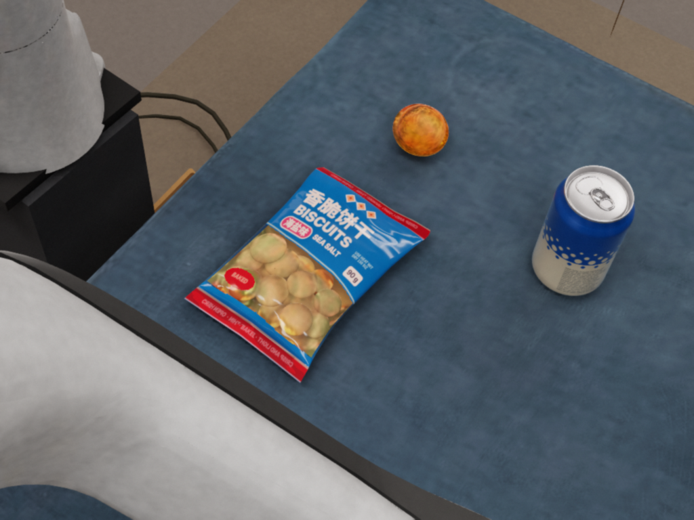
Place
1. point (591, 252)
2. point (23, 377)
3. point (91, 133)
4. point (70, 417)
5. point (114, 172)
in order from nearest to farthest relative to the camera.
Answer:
point (23, 377), point (70, 417), point (591, 252), point (91, 133), point (114, 172)

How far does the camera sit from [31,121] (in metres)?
0.904

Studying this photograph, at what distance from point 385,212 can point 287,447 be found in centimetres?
61.5

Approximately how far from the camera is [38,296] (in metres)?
0.294

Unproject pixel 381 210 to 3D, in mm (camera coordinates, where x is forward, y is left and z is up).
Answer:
(940, -31, 45)

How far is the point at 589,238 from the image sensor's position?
832 millimetres

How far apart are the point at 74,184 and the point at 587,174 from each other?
0.466 meters

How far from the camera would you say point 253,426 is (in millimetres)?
329

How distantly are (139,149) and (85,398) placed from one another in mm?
769

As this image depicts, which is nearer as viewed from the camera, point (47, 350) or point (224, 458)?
point (47, 350)

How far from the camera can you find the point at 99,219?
1049mm

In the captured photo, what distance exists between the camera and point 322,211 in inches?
35.83

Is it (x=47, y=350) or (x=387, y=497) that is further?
(x=387, y=497)

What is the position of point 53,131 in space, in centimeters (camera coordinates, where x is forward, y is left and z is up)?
(92.3, 25.8, 11.3)

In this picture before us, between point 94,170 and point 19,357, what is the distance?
742mm

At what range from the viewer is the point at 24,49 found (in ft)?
2.767

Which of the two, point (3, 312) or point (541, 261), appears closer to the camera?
point (3, 312)

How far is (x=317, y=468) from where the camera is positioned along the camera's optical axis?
13.28 inches

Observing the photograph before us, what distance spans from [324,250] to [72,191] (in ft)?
0.860

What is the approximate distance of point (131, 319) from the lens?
1.057ft

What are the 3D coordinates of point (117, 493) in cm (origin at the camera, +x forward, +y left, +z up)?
(33.5, 7.3, -7.5)

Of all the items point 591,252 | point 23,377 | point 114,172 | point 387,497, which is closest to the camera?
point 23,377

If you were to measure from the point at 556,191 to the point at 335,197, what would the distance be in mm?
194
